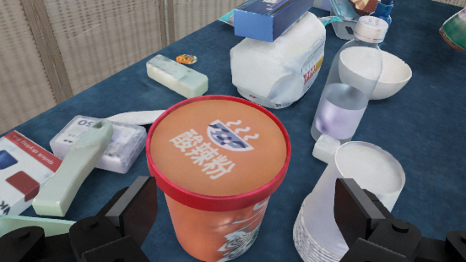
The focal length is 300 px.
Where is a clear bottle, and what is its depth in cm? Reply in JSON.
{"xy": [343, 116], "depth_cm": 37.3}
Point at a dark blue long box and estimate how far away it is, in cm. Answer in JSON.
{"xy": [272, 8], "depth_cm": 36.8}
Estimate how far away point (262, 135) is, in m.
0.253
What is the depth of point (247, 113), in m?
0.274
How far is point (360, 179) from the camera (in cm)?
22.9
